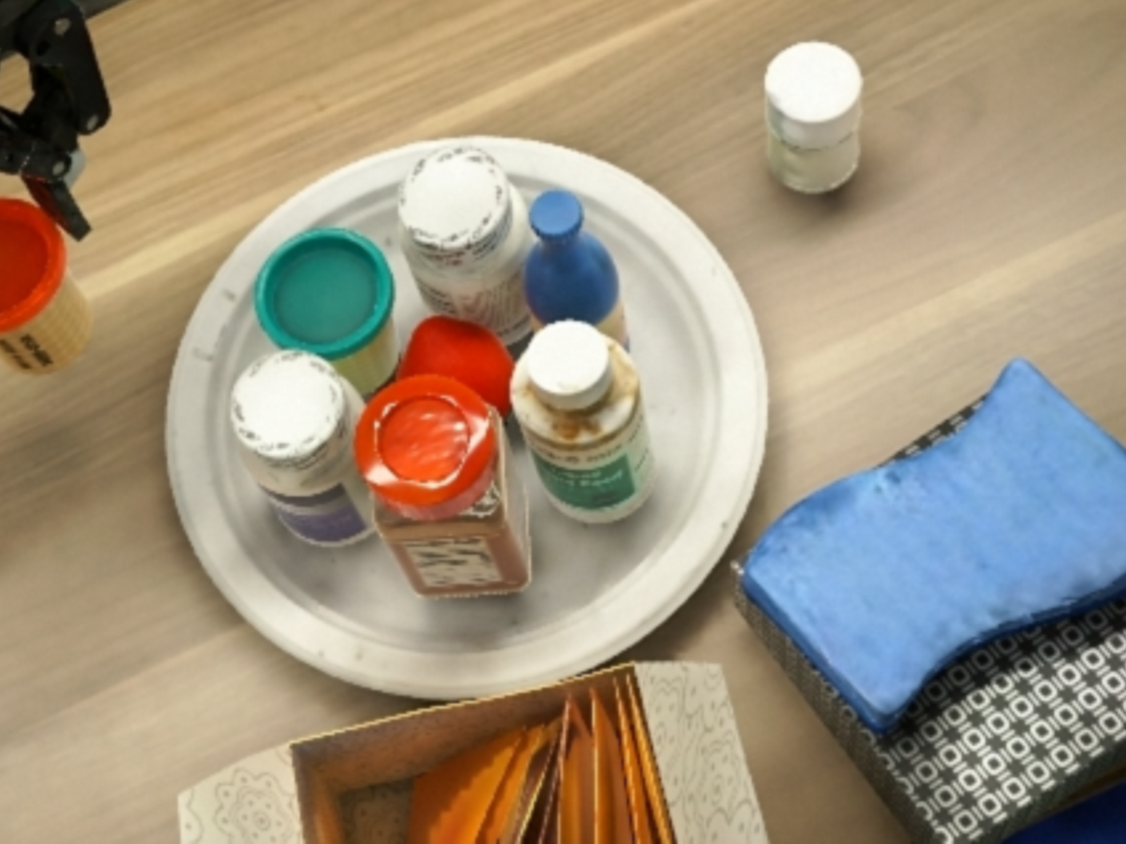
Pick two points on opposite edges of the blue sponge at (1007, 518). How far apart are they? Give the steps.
Real size ≈ 11.2 cm
Edge pixels: (804, 653), (1120, 444)
Size in pixels = √((1120 - 804)² + (653 - 444)²) = 379 px
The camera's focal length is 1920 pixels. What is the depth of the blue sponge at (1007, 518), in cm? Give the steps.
Distance from the camera = focal length · real size / size in pixels = 1920 · 11.2 / 379 = 56.7 cm
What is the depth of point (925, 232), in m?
0.70
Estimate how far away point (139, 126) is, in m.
0.80
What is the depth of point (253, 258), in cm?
73.7
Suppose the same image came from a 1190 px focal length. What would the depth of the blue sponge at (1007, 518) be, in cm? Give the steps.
Distance from the camera = focal length · real size / size in pixels = 1190 · 11.2 / 379 = 35.2 cm
